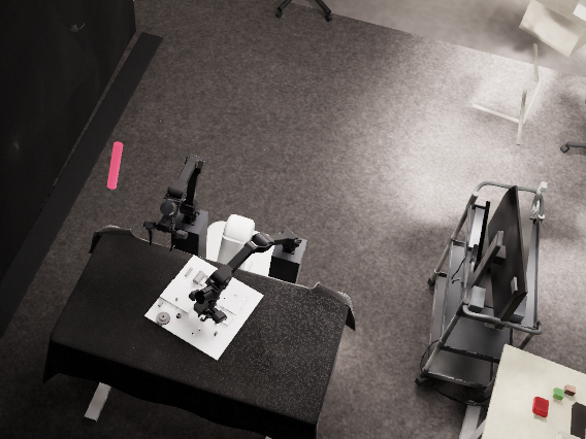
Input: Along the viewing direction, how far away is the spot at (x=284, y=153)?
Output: 5.22m, roughly.
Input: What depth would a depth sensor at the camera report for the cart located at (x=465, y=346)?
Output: That's 4.07m.
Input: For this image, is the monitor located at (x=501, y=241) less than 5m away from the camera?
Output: yes
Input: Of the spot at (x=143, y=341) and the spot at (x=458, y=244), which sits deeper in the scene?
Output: The spot at (x=458, y=244) is the more distant one.
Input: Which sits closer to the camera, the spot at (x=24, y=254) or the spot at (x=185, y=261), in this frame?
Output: Pretty sure it's the spot at (x=185, y=261).
